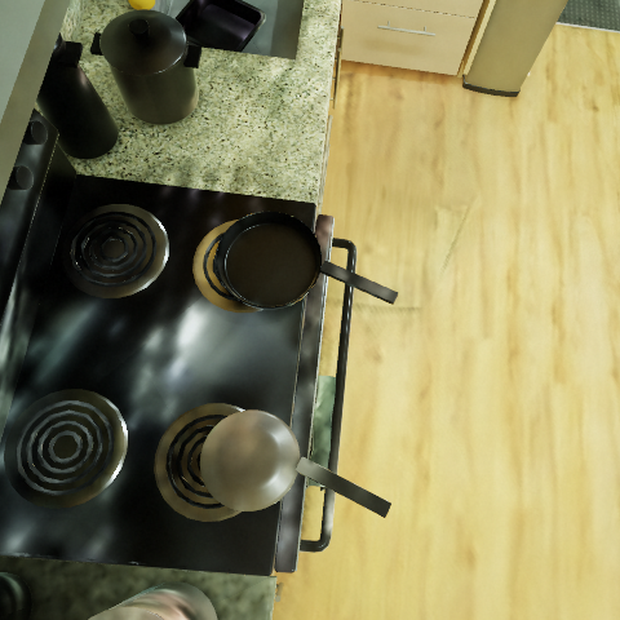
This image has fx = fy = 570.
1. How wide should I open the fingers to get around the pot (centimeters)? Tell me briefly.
Approximately 17.7 cm.
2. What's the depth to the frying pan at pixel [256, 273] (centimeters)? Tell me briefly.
The camera is 114.2 cm from the frying pan at pixel [256, 273].
